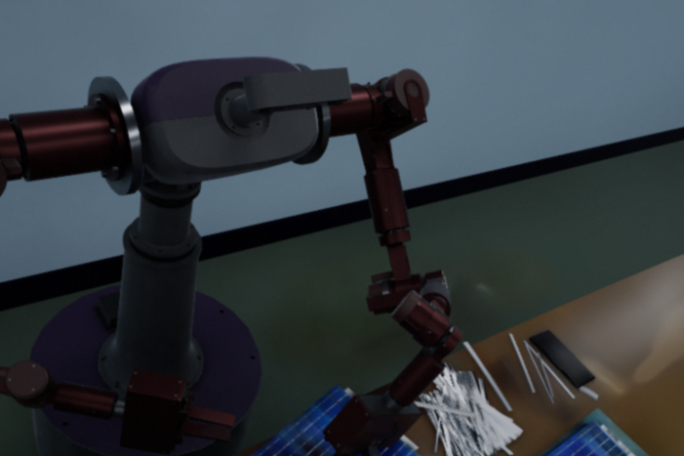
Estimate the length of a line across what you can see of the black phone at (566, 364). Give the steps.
True size ≈ 15.0 cm
Opposite edges: (536, 334), (586, 383)
Size in the image = √((586 - 536)² + (383 - 334)²) = 70 px
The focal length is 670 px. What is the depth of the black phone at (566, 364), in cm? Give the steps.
Depth = focal length × true size / size in the image = 670 × 15.0 / 70 = 143.6 cm
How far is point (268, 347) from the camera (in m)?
2.221
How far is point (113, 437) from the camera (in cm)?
152.1
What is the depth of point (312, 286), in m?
2.483
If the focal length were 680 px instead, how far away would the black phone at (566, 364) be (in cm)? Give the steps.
Depth = focal length × true size / size in the image = 680 × 15.0 / 70 = 145.7 cm
